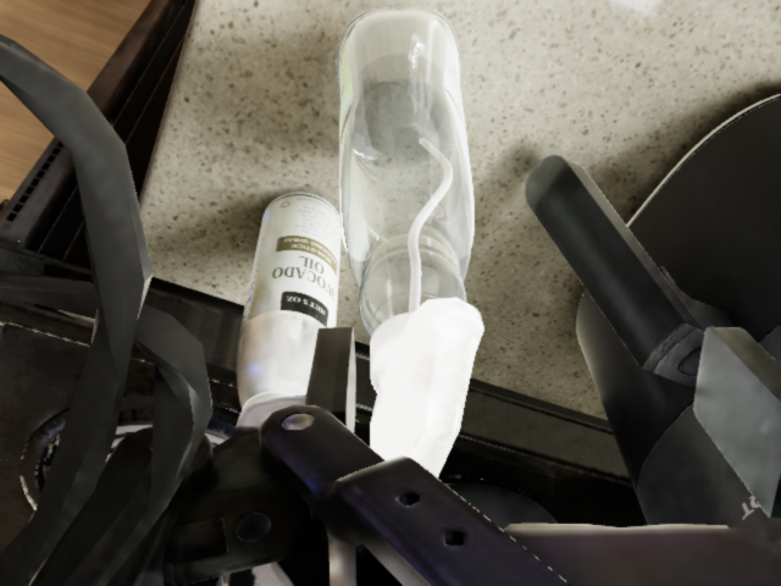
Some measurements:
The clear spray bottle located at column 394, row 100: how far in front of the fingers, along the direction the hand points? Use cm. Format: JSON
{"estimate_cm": 17.1}
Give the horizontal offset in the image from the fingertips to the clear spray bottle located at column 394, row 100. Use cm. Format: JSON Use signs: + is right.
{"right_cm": -2.6}
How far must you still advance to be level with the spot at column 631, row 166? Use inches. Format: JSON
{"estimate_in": 12.8}
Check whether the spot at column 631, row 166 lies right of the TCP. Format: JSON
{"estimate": true}
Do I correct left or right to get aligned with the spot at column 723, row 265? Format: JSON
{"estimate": "right"}
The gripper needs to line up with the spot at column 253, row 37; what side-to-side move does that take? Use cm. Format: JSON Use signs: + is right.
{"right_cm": -10.5}
